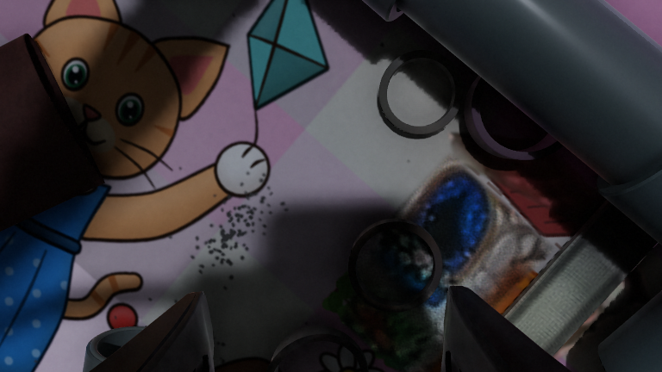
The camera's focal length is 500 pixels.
<question>Which has the larger depth value, the dark ring at (413, 300) or point (641, 370)?</question>
<answer>the dark ring at (413, 300)</answer>
<question>Estimate the distance between the camera and point (515, 234).</question>
<answer>around 13.6 centimetres</answer>
<question>Which is nearest the camera out of point (109, 119) and point (467, 40)?</question>
<answer>point (467, 40)</answer>
<question>From where the camera sits, does point (499, 46) lie nearer than point (252, 58)? Answer yes or no.</question>
<answer>yes</answer>
